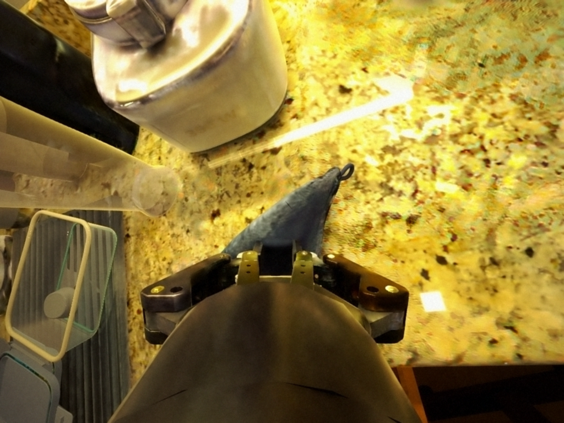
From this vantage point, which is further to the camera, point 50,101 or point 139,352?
point 139,352

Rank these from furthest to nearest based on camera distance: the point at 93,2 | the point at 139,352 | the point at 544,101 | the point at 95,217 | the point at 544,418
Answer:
1. the point at 544,418
2. the point at 95,217
3. the point at 139,352
4. the point at 544,101
5. the point at 93,2

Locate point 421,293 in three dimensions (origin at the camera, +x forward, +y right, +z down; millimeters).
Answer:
(205, 147, 86)

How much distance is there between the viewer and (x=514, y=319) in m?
0.181

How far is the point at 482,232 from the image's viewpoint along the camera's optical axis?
7.70 inches

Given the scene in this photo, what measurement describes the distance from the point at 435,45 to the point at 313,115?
157 millimetres

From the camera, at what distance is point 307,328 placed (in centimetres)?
4.2

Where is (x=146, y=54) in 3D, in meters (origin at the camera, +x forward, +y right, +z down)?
(0.189, -0.132, -0.153)

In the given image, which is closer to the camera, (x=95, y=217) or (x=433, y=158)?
(x=433, y=158)

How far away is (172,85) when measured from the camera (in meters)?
0.177

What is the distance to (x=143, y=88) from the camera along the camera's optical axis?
18.6 cm

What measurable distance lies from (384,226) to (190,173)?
295 mm

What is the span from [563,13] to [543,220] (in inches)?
8.37

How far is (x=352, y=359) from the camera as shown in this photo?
0.130 feet

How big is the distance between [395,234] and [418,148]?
0.102m

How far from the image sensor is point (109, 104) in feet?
0.657

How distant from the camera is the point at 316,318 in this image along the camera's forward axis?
4.6 cm
